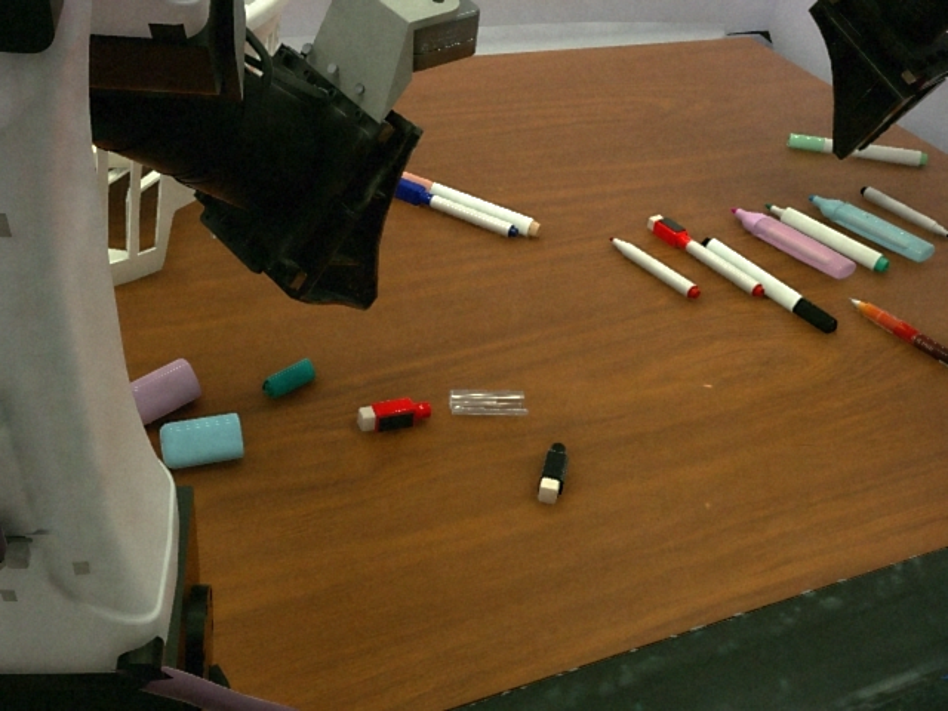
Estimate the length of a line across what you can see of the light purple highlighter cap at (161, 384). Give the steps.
Physical span ≈ 2.4 cm
Edges: (154, 370), (174, 410)
Apparent span = √((174 − 154)² + (410 − 370)²) = 45 px
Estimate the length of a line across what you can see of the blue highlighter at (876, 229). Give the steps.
Physical span ≈ 10.8 cm
Edges: (810, 197), (930, 256)
Apparent span = √((930 − 810)² + (256 − 197)²) = 134 px
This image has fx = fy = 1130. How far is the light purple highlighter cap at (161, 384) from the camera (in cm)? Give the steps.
Distance from the camera = focal length × physical span ÷ apparent span = 1130 × 2.4 ÷ 45 = 60.3 cm
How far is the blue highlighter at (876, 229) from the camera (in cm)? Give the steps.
Distance from the camera = focal length × physical span ÷ apparent span = 1130 × 10.8 ÷ 134 = 91.1 cm
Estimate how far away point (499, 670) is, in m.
0.504
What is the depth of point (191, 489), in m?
0.329
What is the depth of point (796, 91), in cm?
114.3
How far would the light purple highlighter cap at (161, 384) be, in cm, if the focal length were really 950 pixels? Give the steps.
Distance from the camera = focal length × physical span ÷ apparent span = 950 × 2.4 ÷ 45 = 50.7 cm
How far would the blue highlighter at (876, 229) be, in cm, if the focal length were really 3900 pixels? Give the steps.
Distance from the camera = focal length × physical span ÷ apparent span = 3900 × 10.8 ÷ 134 = 314.3 cm
